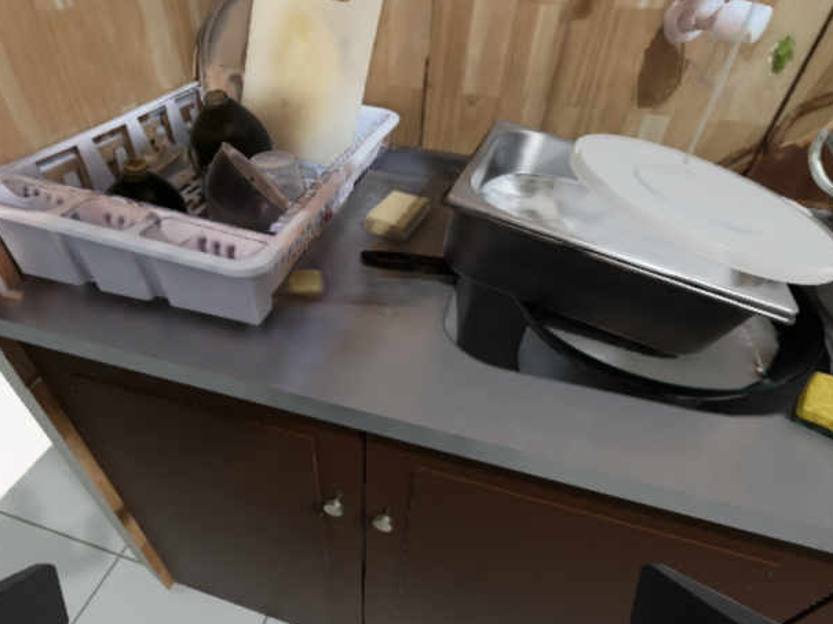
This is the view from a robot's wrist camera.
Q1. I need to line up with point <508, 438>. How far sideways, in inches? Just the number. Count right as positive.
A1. 5.2

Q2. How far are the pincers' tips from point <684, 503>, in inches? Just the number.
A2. 17.2

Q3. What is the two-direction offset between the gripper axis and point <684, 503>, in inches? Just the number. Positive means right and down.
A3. [10.7, 7.4]

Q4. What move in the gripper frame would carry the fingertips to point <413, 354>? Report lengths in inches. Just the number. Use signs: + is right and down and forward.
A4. [2.1, 4.2, 16.9]

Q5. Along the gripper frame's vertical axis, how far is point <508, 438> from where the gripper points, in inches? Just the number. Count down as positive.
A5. 6.0

